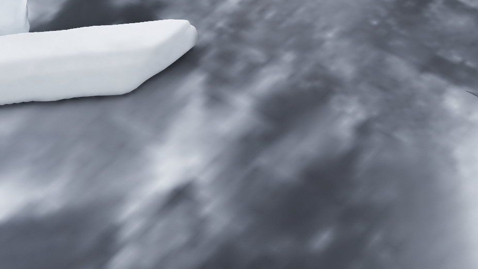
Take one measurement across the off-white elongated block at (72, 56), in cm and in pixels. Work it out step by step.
Real size ≈ 4.5 cm
Opposite edges: (70, 28), (77, 97)
Size in the image = √((77 - 70)² + (97 - 28)²) = 69 px
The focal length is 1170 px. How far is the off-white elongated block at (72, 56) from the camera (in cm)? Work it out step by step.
Distance = focal length × real size / size in the image = 1170 × 4.5 / 69 = 76.3 cm
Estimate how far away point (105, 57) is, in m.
0.748
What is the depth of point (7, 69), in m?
0.738
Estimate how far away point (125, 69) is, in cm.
75.3
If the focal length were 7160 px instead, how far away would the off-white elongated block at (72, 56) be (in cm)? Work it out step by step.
Distance = focal length × real size / size in the image = 7160 × 4.5 / 69 = 467.0 cm
